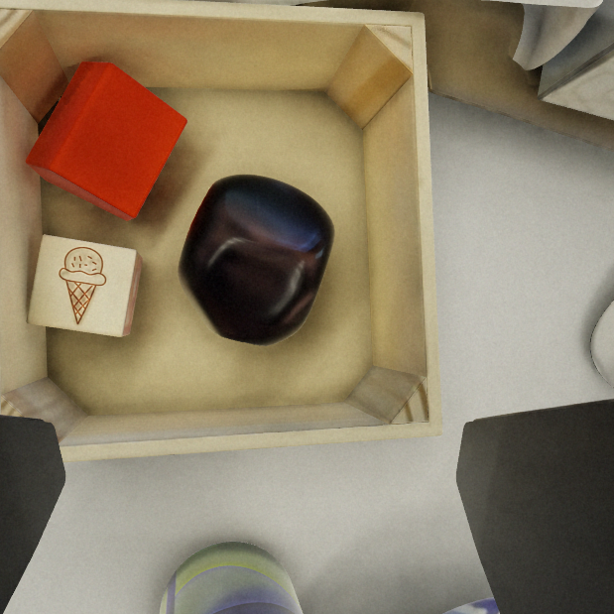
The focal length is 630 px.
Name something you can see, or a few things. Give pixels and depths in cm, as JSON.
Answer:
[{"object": "red toy", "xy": [98, 147], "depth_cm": 19.8}, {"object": "wooden cube", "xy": [79, 289], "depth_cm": 20.1}]

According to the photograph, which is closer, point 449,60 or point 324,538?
point 449,60

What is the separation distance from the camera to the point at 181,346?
23.5 cm

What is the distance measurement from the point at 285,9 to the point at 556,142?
142mm

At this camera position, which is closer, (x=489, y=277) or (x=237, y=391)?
(x=237, y=391)

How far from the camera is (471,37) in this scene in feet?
0.693

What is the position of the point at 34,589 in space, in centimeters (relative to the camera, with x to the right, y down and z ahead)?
(-9.9, 10.3, 22.7)

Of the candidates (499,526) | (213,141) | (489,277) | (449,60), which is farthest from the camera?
(489,277)

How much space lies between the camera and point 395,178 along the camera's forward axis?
21.3 centimetres

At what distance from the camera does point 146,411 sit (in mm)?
232

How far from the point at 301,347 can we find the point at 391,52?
4.37 inches

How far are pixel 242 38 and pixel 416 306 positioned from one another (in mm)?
101

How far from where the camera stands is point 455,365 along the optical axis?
0.850 feet

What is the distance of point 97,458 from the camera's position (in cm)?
17.4

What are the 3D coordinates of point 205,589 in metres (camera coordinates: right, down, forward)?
(-0.032, 0.090, 0.201)

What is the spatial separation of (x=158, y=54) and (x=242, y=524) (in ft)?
0.567

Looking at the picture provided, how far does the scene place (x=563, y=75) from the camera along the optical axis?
193mm

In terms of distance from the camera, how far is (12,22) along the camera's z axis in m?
0.172
